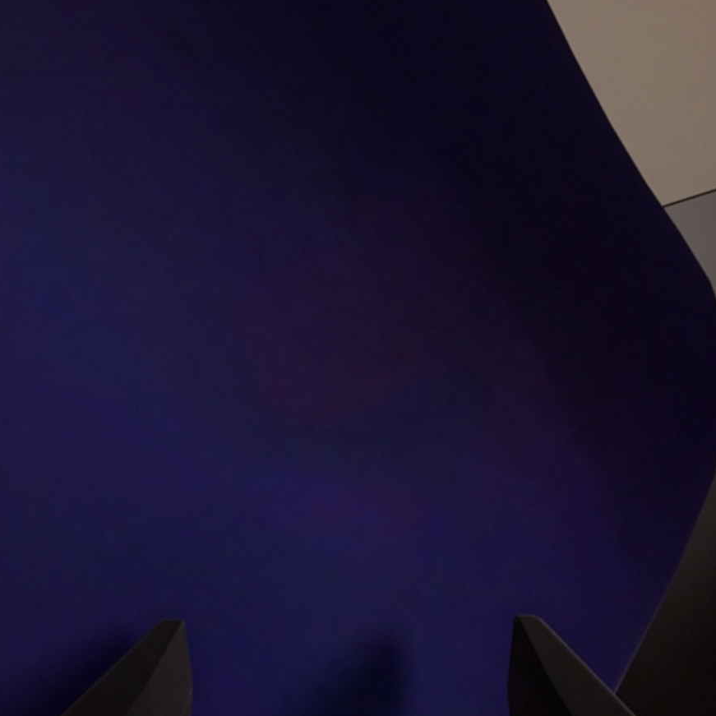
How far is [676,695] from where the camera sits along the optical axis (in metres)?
0.659

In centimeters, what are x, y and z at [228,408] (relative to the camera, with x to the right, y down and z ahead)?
(-2.1, 0.8, 12.7)

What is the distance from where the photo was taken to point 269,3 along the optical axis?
0.431 feet

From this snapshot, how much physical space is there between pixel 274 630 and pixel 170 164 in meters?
0.078

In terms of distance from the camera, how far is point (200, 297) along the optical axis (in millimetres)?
128

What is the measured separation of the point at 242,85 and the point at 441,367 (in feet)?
0.191

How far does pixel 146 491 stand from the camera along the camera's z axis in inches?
4.94

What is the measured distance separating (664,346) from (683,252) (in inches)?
0.86

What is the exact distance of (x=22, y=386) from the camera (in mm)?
125

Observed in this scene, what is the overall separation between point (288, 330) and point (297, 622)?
0.048m

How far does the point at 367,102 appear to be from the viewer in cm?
13.4

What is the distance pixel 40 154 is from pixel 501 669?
0.386ft

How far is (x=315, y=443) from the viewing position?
0.128m

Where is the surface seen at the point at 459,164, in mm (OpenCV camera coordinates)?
(18, -34, 137)

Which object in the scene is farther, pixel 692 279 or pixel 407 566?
pixel 692 279

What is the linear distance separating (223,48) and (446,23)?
0.041 metres

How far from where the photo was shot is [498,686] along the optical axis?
139 mm

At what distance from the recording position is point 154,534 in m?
0.126

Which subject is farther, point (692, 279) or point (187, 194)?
point (692, 279)

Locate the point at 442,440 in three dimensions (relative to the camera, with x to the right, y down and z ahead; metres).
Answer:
(0.014, 0.014, 0.131)

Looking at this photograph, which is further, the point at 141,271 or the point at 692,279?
the point at 692,279
